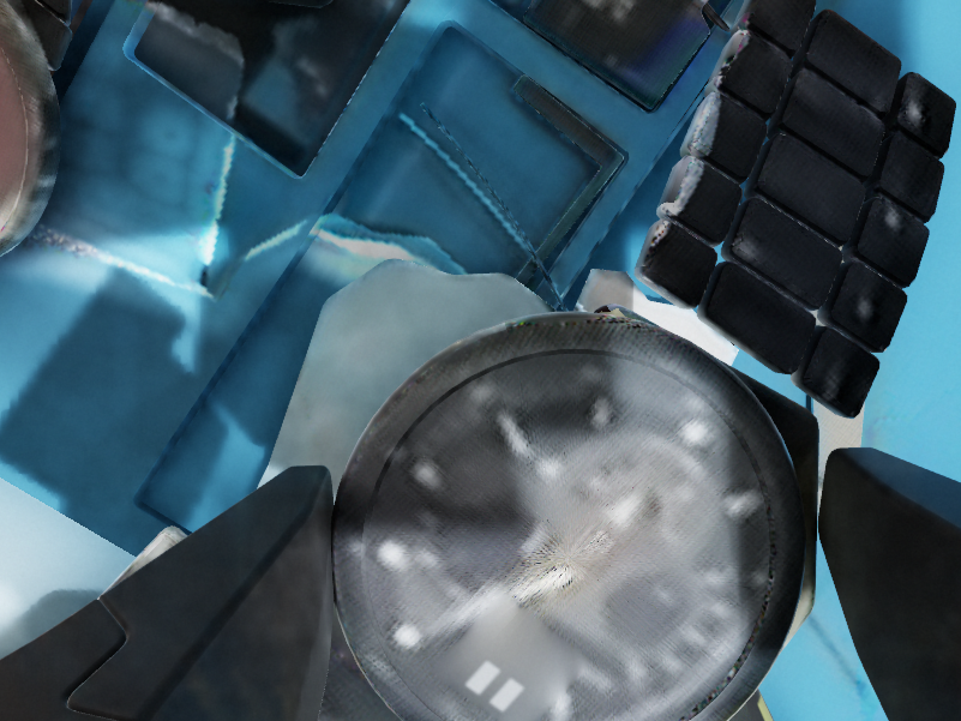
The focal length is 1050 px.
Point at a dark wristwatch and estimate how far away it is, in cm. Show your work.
Pixel: (635, 548)
Endpoints: (352, 450), (749, 699)
Apparent size = √((749 − 352)² + (699 − 450)²) = 469 px
Physical size ≈ 4.7 cm
Depth = focal length × physical size ÷ apparent size = 1050 × 4.7 ÷ 469 = 10.5 cm
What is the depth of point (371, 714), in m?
0.115
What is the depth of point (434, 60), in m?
0.156
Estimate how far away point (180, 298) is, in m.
0.162
